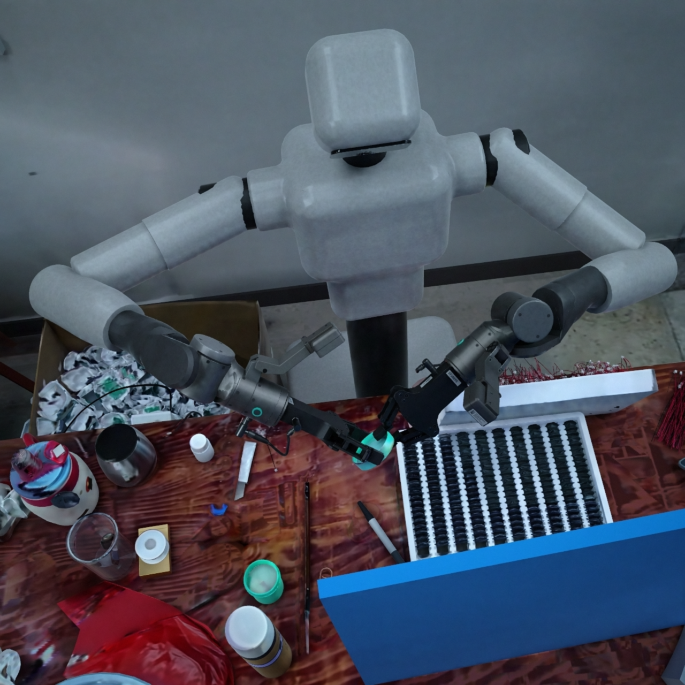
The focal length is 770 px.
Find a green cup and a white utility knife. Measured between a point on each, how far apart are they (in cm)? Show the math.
Green cup: at (266, 572), depth ≈ 132.2 cm
White utility knife: at (245, 478), depth ≈ 146.5 cm
Difference in the image plane ≈ 14.8 cm
Depth difference = 146.5 - 132.2 = 14.3 cm
Straight-line distance = √(difference in the image plane² + depth difference²) = √(14.8² + 14.3²) = 20.6 cm
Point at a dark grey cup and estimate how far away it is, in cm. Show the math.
Pixel: (126, 467)
Edges: (106, 428), (144, 481)
Size in the image = √((144 - 106)² + (481 - 428)²) = 65 px
Actual size ≈ 12.6 cm
Depth = focal length · actual size / size in the image = 770 · 12.6 / 65 = 149.3 cm
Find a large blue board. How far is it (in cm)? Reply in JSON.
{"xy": [548, 572], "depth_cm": 80.4}
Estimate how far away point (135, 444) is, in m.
1.42
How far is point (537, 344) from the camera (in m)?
1.07
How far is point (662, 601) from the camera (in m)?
1.05
